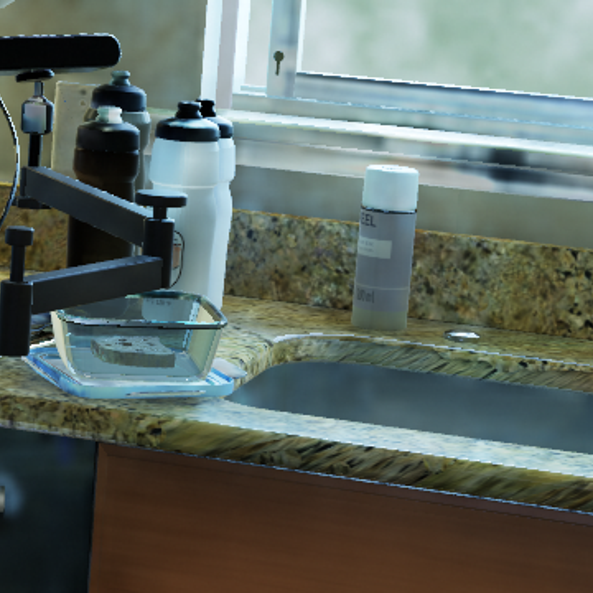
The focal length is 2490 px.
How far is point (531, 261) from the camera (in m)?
2.742
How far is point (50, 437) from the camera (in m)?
2.323
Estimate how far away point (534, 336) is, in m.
2.734
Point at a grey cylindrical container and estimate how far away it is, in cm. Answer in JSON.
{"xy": [384, 274], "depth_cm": 269.4}
